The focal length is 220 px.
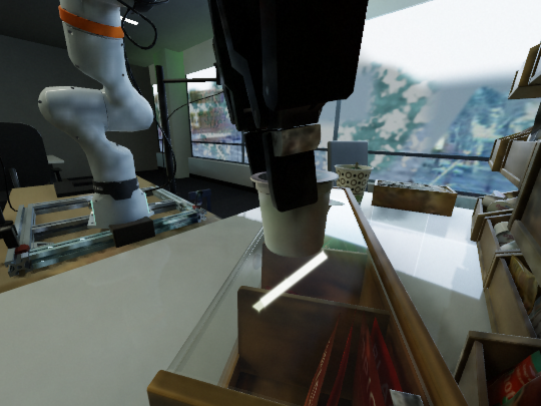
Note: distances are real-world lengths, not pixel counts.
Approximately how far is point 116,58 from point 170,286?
22.48 inches

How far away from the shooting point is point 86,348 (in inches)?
7.58

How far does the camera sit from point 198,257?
34.0cm

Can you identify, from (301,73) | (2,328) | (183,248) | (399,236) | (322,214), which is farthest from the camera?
(399,236)

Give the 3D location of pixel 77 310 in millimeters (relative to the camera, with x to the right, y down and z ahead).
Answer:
(-207, 115, 233)

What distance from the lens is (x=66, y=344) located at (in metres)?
0.196

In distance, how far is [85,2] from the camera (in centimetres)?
42.8

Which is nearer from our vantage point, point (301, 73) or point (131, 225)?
point (301, 73)

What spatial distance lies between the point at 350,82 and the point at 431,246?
43.3 cm

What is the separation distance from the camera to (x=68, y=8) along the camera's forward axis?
0.437m

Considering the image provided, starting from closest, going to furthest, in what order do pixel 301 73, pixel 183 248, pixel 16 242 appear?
pixel 301 73, pixel 183 248, pixel 16 242

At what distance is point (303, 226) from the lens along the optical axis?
0.117m

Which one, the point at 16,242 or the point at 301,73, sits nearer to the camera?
the point at 301,73

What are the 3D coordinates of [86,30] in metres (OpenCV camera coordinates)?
(-0.389, -0.365, 0.457)

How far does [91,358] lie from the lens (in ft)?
0.605

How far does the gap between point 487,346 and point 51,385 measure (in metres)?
0.313

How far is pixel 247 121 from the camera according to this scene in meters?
0.133

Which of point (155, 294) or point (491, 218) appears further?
point (491, 218)

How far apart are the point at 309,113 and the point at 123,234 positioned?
723mm

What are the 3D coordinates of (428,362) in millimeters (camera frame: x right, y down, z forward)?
(64, 64, 89)

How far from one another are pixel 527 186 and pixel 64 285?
1.441ft

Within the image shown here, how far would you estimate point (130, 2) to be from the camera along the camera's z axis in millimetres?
421

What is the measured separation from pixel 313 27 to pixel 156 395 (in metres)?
0.125
